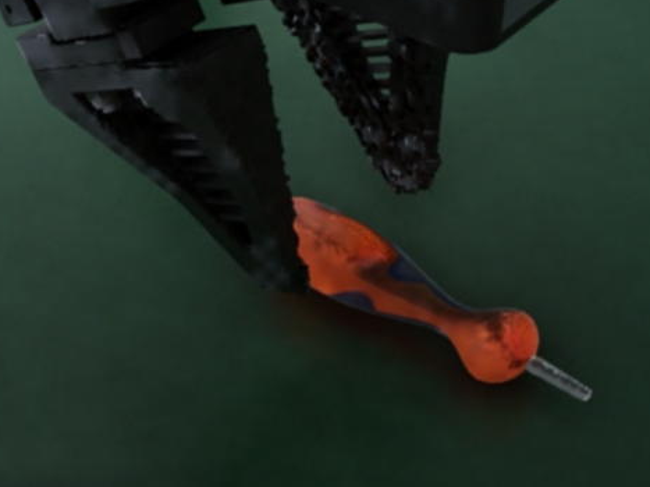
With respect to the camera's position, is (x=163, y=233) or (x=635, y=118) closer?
(x=163, y=233)

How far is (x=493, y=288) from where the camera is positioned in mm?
286

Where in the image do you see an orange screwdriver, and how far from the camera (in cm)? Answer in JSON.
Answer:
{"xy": [505, 342], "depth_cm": 24.7}

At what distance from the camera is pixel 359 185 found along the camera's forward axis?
32.7 cm

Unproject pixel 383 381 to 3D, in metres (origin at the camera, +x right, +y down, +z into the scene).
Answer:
(0.015, 0.035, 0.263)

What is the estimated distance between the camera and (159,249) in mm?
310

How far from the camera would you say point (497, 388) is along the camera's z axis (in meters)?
0.26

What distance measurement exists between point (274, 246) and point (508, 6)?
0.312 ft

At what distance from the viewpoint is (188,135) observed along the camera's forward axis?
0.24 m

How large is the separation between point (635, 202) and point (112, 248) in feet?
0.51

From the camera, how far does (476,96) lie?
0.36 meters

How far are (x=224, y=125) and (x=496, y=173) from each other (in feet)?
0.44

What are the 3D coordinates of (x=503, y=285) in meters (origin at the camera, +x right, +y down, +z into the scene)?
(0.049, 0.012, 0.287)

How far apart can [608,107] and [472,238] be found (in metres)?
0.08

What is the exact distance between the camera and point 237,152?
0.22 metres

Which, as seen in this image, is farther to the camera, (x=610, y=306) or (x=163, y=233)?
(x=163, y=233)

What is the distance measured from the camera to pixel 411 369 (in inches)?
10.45

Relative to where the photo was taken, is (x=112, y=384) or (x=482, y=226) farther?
(x=482, y=226)
